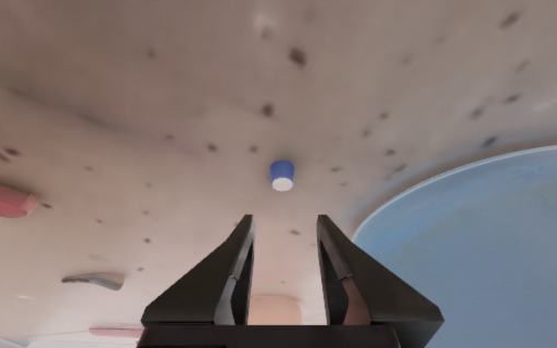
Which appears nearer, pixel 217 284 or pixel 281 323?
pixel 217 284

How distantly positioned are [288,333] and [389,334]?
2.7 centimetres

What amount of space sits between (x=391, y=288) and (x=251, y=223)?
0.072 metres

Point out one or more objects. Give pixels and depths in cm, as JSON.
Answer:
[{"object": "blue cap", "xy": [281, 176], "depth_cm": 17.4}]

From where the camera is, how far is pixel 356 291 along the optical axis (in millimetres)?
79

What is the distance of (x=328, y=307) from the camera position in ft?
0.382

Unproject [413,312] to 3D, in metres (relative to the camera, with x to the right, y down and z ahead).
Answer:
(0.038, 0.039, 0.068)

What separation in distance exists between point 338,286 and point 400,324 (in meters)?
0.056

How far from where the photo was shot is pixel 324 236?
0.405 feet

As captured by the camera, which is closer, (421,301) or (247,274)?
(421,301)

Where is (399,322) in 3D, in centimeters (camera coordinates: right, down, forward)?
(3.3, 4.1, 6.7)

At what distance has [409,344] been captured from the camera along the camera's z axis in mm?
74

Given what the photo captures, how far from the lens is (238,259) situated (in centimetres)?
9.5

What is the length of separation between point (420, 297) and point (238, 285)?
3.24 inches

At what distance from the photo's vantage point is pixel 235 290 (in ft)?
0.397

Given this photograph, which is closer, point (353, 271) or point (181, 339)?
point (181, 339)

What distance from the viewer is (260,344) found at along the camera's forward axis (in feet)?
0.202

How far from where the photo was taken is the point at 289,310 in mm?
439
